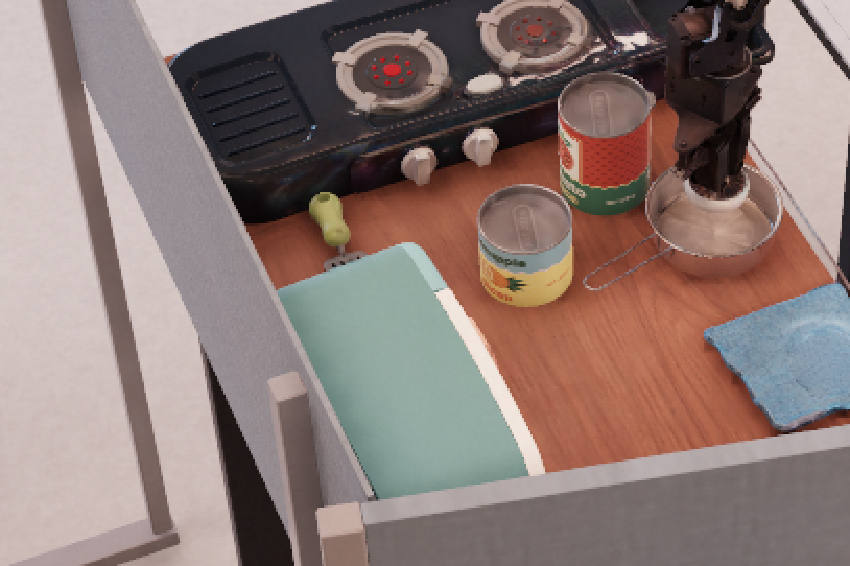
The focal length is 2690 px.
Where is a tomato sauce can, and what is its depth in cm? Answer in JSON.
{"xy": [606, 186], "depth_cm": 190.7}
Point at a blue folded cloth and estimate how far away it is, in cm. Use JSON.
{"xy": [811, 376], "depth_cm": 181.7}
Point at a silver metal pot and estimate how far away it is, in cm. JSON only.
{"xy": [667, 209], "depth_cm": 193.3}
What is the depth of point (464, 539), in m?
1.528
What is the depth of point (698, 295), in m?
1.880
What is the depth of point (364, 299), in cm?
167.0
